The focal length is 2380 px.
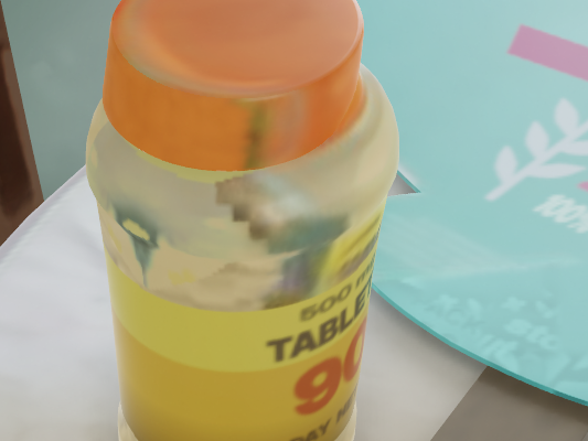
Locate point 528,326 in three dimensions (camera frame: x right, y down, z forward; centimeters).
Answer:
(5.2, 2.4, 52.6)

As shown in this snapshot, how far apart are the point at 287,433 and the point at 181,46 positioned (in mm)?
85

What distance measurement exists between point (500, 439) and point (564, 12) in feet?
0.507

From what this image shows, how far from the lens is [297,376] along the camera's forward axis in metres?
0.457

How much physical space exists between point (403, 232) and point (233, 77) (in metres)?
0.139

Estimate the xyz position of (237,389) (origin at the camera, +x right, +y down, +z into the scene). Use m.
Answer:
(-0.011, 0.032, 0.455)

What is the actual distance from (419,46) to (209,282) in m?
0.185

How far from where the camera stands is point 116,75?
428 millimetres

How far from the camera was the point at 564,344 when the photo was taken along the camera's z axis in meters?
0.522

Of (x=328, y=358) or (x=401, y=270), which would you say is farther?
(x=401, y=270)

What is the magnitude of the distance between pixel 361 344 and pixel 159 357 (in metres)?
0.042

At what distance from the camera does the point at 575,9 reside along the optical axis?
2.029ft

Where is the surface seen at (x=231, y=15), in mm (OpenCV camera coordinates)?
(-11, -37, 434)

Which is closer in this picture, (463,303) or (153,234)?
(153,234)

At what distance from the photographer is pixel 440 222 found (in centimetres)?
55.4

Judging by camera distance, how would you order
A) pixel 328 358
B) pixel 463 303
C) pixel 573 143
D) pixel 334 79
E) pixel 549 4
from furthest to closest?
pixel 549 4 → pixel 573 143 → pixel 463 303 → pixel 328 358 → pixel 334 79

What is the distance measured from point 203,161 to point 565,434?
0.401 ft

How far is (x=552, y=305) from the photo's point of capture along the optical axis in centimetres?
53.1

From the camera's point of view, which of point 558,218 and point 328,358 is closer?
point 328,358

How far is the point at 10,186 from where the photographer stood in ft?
3.425

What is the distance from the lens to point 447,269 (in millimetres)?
541

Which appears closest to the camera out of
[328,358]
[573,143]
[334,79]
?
[334,79]

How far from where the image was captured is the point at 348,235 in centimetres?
43.9
